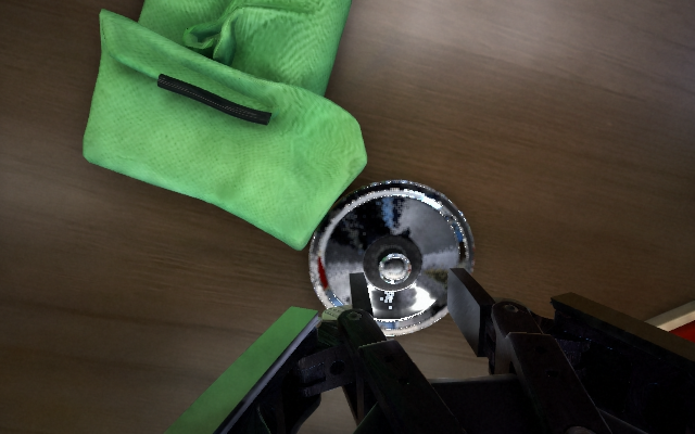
Seen from the camera, the green towel at (267, 149) lies at a depth of 17.1cm.
Along the camera's viewing axis, the point at (66, 141) is 18.8cm out.
Comparing the point at (0, 103) and the point at (591, 313), the more distant object is the point at (0, 103).
